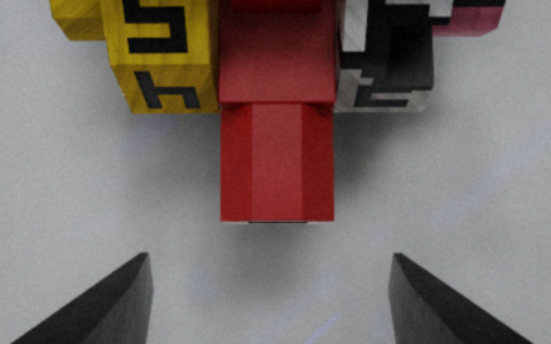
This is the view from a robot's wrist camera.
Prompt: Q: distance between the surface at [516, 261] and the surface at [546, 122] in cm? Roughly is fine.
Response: 4 cm

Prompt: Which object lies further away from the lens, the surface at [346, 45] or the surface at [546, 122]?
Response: the surface at [546, 122]

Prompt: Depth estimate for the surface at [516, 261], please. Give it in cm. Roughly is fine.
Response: 17 cm

